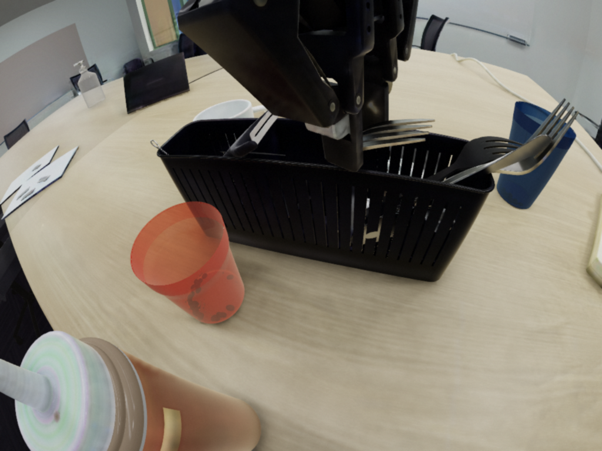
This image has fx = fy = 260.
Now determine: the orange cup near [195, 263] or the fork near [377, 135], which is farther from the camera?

Between the fork near [377, 135] and the orange cup near [195, 263], the one that lies farther from the camera is the orange cup.

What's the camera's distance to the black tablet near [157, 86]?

In this image, the depth of the black tablet near [157, 86] is roughly 27.5 in.

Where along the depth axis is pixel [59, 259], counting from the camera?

The distance from the camera to pixel [59, 259] comes out to 10.9 in.

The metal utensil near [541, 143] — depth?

From the lens, the metal utensil near [541, 143] is about 3.9 in away.

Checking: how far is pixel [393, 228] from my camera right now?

The estimated depth of pixel [393, 228] from the camera is 7.0 in.

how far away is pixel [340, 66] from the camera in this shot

The distance between the lens and pixel [340, 66] is 3.2 in.

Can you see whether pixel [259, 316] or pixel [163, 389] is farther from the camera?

Ranking pixel [259, 316] and pixel [163, 389] by depth, the farther comes out as pixel [259, 316].

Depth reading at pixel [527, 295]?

As far as I can tell, pixel [527, 295] is 7.0 in from the camera.

